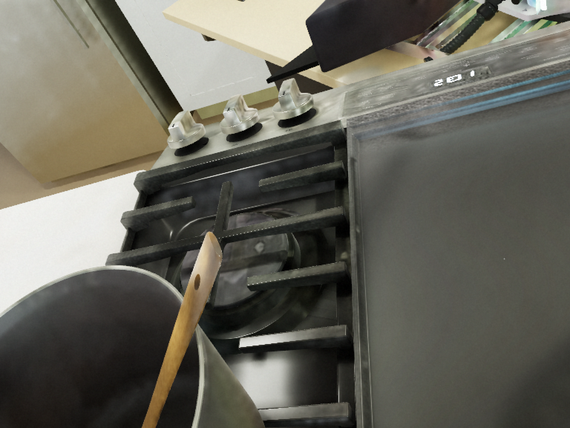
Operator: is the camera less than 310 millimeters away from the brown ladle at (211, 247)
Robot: Yes.
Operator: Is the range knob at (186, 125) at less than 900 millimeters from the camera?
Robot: Yes.
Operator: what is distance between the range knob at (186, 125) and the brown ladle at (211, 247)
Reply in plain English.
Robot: The segment joining the range knob at (186, 125) and the brown ladle at (211, 247) has a length of 450 millimeters.
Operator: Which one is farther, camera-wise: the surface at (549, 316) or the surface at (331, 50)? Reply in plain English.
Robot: Between the surface at (549, 316) and the surface at (331, 50), the one lying at greater depth is the surface at (331, 50).
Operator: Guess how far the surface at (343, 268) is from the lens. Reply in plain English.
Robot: The estimated depth of the surface at (343, 268) from the camera is 412 millimeters.
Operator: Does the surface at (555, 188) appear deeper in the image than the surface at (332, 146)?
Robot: No.
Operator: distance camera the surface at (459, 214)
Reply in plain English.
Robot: The z-distance from the camera to the surface at (459, 214) is 417 millimeters.
